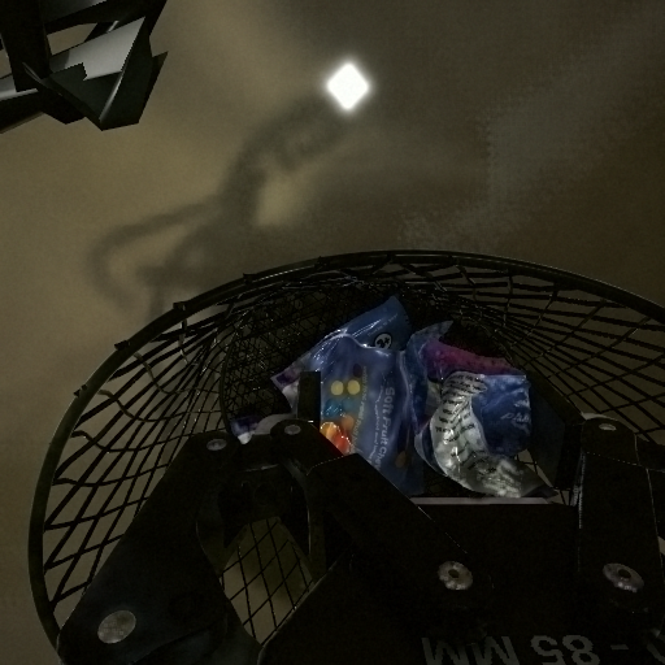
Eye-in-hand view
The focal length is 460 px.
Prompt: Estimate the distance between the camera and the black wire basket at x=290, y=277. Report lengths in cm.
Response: About 9.4cm.

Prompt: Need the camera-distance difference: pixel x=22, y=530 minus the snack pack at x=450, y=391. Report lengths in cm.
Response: About 10.0cm.

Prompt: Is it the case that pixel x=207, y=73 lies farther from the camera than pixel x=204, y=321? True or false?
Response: True.

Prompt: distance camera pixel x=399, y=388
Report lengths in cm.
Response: About 18.4cm.

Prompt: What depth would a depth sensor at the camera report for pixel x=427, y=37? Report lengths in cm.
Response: About 17.6cm.

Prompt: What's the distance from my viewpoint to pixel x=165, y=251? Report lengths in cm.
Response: About 20.3cm.

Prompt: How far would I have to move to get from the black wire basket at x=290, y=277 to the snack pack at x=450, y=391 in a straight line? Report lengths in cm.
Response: About 8.0cm.

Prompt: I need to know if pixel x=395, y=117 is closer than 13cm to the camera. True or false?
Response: False.

